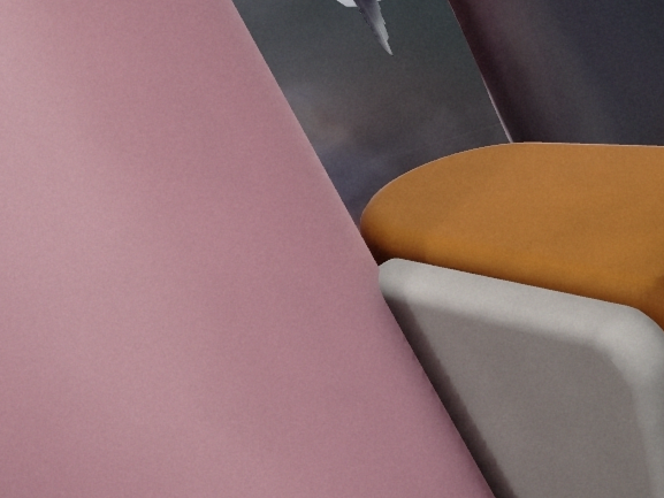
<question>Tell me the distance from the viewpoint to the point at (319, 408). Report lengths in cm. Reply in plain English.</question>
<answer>Roughly 7.8 cm from the viewpoint.</answer>
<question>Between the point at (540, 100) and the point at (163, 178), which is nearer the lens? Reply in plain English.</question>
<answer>The point at (163, 178) is closest.</answer>
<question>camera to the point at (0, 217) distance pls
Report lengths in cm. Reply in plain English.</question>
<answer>The depth is 7.3 cm.</answer>
